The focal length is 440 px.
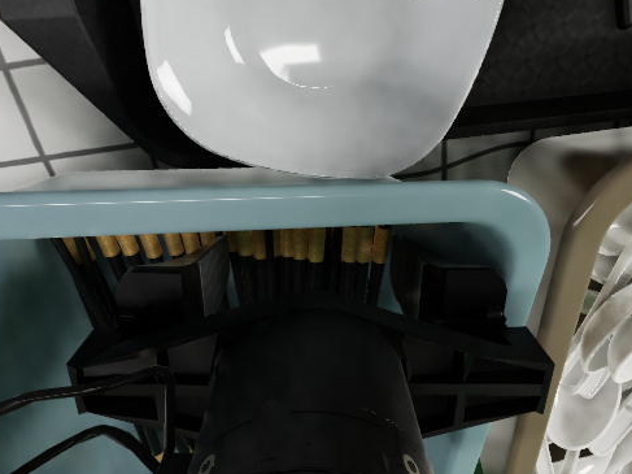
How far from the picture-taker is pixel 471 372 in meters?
0.14

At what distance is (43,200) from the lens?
0.11m

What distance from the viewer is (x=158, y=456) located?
294 mm

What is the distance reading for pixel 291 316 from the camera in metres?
0.12

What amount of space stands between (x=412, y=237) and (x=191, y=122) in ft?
0.36

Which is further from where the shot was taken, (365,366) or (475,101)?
(475,101)

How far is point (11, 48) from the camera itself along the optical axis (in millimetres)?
169

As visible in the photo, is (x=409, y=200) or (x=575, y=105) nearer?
(x=409, y=200)

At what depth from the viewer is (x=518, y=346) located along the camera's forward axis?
5.46 inches

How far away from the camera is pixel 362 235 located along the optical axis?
19.8 centimetres

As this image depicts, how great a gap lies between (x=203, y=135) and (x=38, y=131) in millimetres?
83

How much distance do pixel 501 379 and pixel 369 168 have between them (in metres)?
0.09

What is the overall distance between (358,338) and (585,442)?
20.9 cm

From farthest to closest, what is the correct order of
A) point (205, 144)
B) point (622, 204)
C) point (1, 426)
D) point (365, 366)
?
point (1, 426) → point (205, 144) → point (622, 204) → point (365, 366)

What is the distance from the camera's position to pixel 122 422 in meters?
0.28

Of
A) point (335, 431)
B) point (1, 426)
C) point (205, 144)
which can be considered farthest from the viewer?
point (1, 426)

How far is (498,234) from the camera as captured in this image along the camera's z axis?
0.14m

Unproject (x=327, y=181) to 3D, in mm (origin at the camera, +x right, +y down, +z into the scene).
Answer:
(5, -23, 178)

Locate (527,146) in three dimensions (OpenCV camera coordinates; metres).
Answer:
(0.110, -0.048, 0.225)

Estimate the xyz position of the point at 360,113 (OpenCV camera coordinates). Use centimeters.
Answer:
(1.9, -5.4, 18.6)

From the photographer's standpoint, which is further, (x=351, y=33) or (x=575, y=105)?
(x=575, y=105)

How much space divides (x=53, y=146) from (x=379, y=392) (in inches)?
6.94
